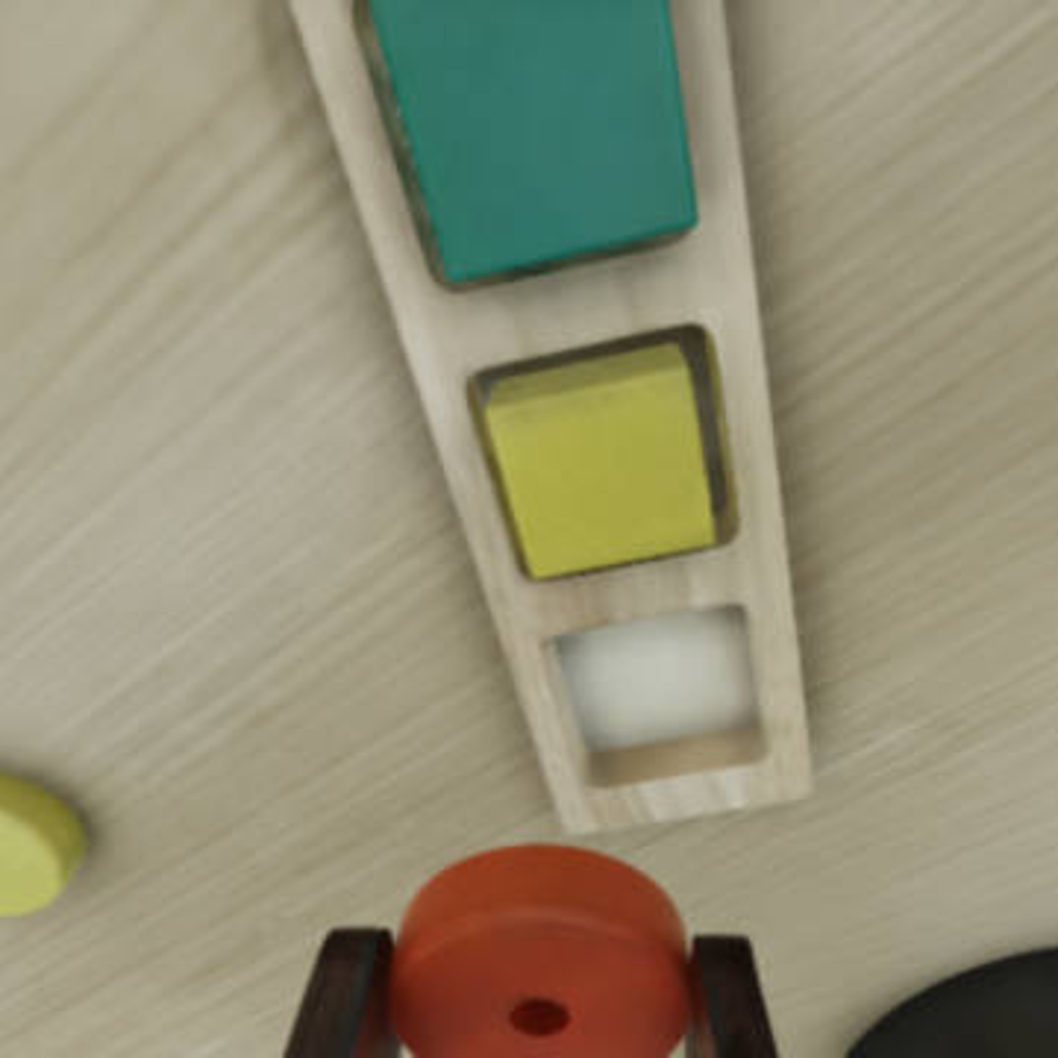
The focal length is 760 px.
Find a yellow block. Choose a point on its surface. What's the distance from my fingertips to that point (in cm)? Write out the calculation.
Where the fingertips would meet: at (542, 966), depth: about 9.7 cm
Yellow block: at (624, 451), depth: about 11.8 cm
Forward = object depth - fingertip depth = 11.8 - 9.7 = 2.1 cm
Right of the fingertips: about 1.2 cm
Down from the fingertips: about -6.8 cm
Distance = sqrt(forward^2 + right^2 + down^2) = sqrt(2.1^2 + 1.2^2 + (-6.8)^2) = 7.2 cm
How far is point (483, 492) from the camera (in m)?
0.126
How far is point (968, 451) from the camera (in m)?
0.140
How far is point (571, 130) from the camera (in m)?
0.091
